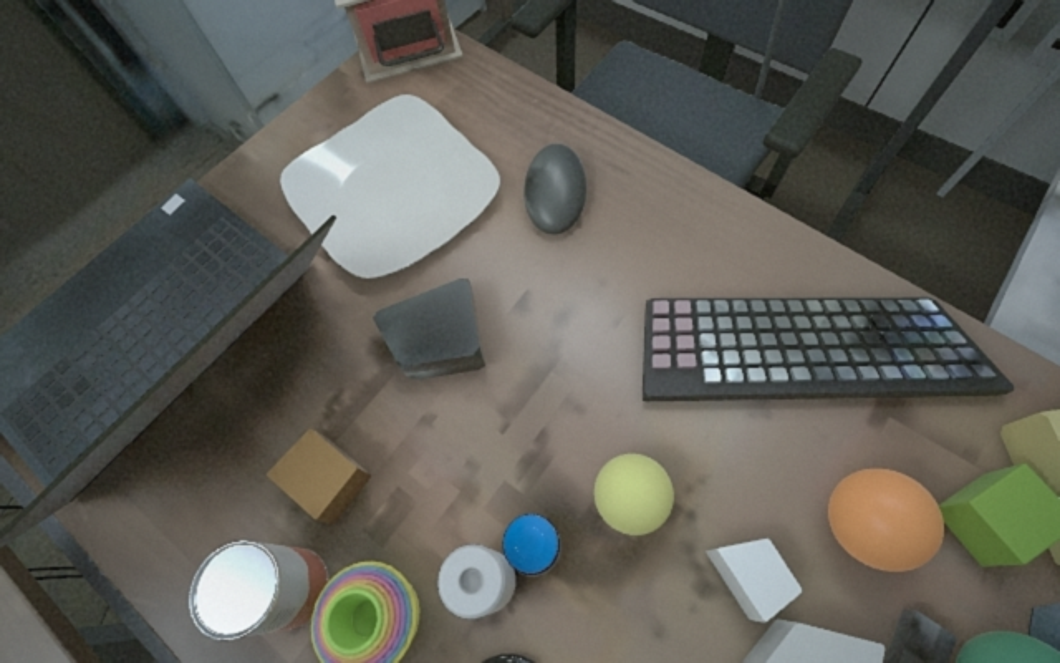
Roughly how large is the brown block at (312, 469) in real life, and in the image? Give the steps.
True size ≈ 7.3 cm
Endpoints: (289, 449), (350, 503)
Apparent size = √((350 − 289)² + (503 − 449)²) = 81 px
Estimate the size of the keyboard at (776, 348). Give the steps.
True size ≈ 31.0 cm
Endpoints: (644, 350), (978, 347)
Apparent size = √((978 − 644)² + (350 − 347)²) = 334 px
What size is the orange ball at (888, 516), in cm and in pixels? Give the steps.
True size ≈ 7.4 cm
Endpoints: (851, 554), (920, 485)
Apparent size = √((920 − 851)² + (554 − 485)²) = 98 px
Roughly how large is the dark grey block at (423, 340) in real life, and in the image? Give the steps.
True size ≈ 8.7 cm
Endpoints: (392, 353), (478, 320)
Apparent size = √((478 − 392)² + (353 − 320)²) = 92 px
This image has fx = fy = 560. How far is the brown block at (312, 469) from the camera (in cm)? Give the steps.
Distance = focal length × true size ÷ apparent size = 560 × 7.3 ÷ 81 = 50.5 cm
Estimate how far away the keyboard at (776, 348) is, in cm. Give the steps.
Distance = focal length × true size ÷ apparent size = 560 × 31.0 ÷ 334 = 52.0 cm
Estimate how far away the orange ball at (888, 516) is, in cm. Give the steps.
Distance = focal length × true size ÷ apparent size = 560 × 7.4 ÷ 98 = 42.3 cm
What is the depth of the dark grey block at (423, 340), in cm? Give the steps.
Distance = focal length × true size ÷ apparent size = 560 × 8.7 ÷ 92 = 53.0 cm
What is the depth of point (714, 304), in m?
0.550
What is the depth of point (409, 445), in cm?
53.4
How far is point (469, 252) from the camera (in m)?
0.619
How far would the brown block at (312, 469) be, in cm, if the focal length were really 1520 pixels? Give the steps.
Distance = focal length × true size ÷ apparent size = 1520 × 7.3 ÷ 81 = 137.0 cm
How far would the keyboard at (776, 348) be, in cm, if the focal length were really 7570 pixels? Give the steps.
Distance = focal length × true size ÷ apparent size = 7570 × 31.0 ÷ 334 = 702.6 cm
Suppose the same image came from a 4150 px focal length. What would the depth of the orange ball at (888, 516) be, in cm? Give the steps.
Distance = focal length × true size ÷ apparent size = 4150 × 7.4 ÷ 98 = 313.4 cm
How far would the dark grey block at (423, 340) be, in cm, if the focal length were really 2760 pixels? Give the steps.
Distance = focal length × true size ÷ apparent size = 2760 × 8.7 ÷ 92 = 261.0 cm
